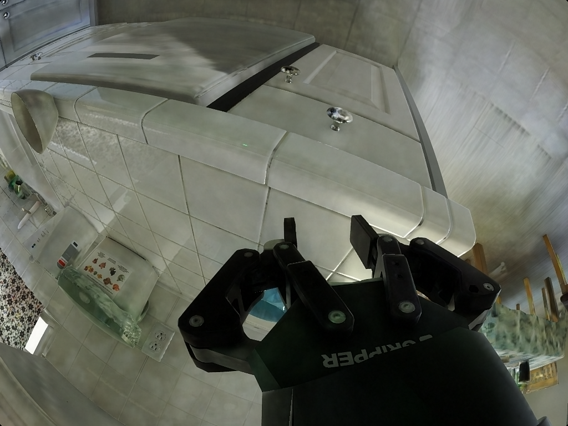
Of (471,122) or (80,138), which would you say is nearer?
(80,138)

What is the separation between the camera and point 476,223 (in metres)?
1.191

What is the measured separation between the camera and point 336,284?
0.098m

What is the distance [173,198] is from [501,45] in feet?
4.098

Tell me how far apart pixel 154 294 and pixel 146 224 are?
388 millimetres

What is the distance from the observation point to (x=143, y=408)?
45.1cm

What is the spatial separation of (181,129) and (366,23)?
933 millimetres

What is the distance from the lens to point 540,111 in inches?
23.82

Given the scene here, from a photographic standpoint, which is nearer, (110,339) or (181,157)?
(181,157)

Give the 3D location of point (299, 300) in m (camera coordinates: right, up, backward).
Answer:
(0.006, -0.036, -0.094)

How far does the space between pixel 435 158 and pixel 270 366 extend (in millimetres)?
383

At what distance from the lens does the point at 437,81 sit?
780 millimetres

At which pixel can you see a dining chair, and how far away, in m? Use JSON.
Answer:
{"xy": [550, 249], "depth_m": 0.904}

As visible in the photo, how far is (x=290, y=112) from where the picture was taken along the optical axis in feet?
1.028

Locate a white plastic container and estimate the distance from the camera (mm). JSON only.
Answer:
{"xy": [57, 239], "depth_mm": 490}

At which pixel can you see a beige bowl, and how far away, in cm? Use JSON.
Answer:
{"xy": [33, 123], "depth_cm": 25.6}

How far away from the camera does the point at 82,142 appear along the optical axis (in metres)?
0.302

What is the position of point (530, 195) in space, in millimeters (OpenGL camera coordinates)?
(1431, 102, -899)

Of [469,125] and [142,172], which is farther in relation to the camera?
[469,125]

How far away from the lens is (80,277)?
1.549 feet
